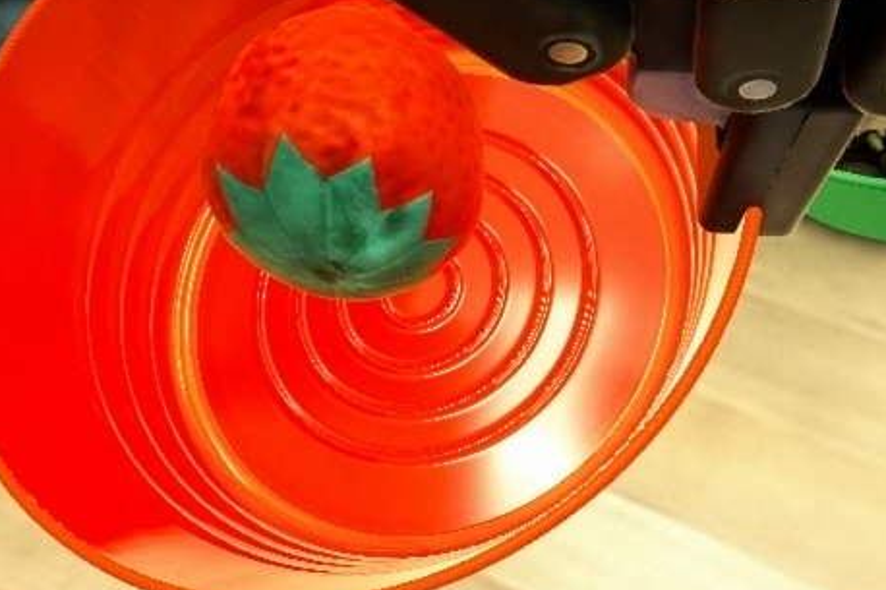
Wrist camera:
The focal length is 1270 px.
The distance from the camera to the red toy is 179 millimetres.
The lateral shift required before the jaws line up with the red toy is 52 millimetres to the left.
